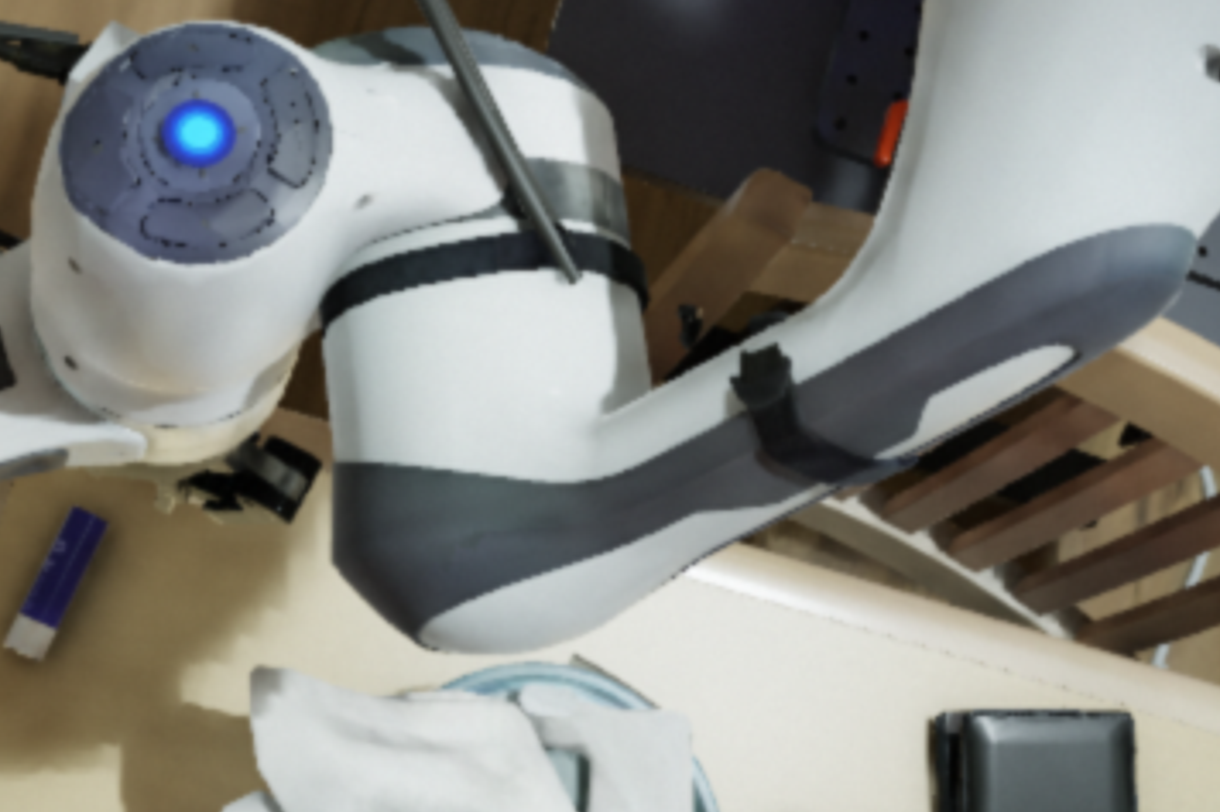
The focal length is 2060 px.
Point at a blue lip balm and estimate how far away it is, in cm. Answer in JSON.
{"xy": [73, 543], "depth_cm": 90.6}
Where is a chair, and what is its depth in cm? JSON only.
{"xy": [1201, 402], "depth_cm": 92.6}
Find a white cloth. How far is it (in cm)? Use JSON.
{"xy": [474, 793], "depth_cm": 82.6}
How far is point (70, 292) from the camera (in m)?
0.566
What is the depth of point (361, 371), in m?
0.584
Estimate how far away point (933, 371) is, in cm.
48.9
